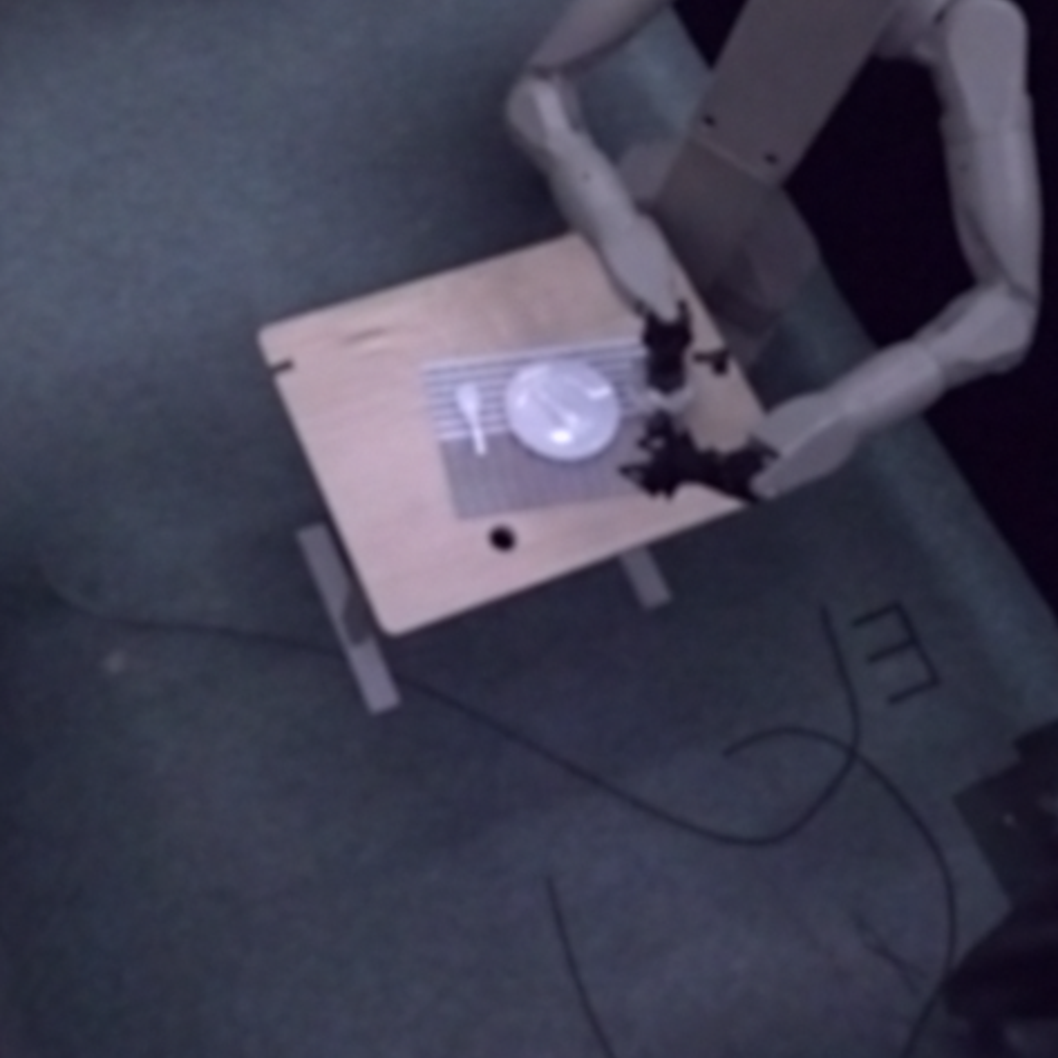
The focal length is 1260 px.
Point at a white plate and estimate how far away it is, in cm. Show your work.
Location: (582, 383)
Endpoints: (521, 368), (601, 448)
Span in the image = sqrt((601 - 521)^2 + (448 - 368)^2) = 113 px
True span ≈ 20.2 cm
Distance from the camera = focal length * true span / span in the image = 1260 * 20.2 / 113 = 225.2 cm
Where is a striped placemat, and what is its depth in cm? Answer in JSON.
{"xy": [488, 488], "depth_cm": 216.0}
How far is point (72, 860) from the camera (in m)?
2.452
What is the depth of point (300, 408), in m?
2.186
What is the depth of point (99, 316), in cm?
292.5
